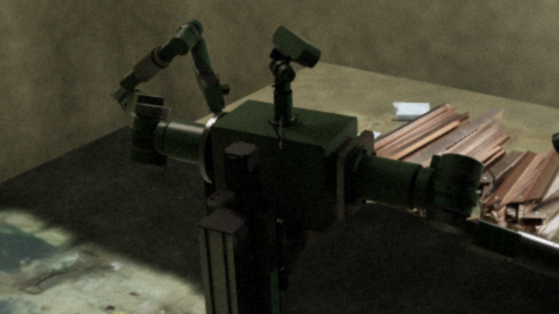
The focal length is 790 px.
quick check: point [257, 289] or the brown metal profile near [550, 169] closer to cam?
point [257, 289]
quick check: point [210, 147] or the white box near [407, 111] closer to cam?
point [210, 147]
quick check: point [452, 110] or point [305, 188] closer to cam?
point [305, 188]
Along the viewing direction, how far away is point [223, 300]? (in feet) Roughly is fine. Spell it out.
five feet
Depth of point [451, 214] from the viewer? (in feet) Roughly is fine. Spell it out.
five feet
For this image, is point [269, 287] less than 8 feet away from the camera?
yes
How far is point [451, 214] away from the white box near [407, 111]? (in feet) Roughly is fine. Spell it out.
four feet
